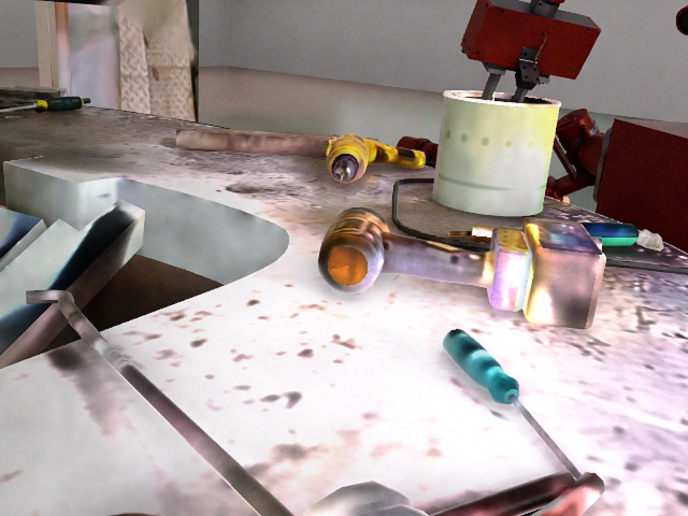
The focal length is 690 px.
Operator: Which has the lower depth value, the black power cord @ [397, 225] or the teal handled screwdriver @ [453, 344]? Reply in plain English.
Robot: The teal handled screwdriver, by the look of it.
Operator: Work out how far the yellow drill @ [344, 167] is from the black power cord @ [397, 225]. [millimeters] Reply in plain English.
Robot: 181 mm
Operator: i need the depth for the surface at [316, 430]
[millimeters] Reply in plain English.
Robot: Somewhere near 416 mm.
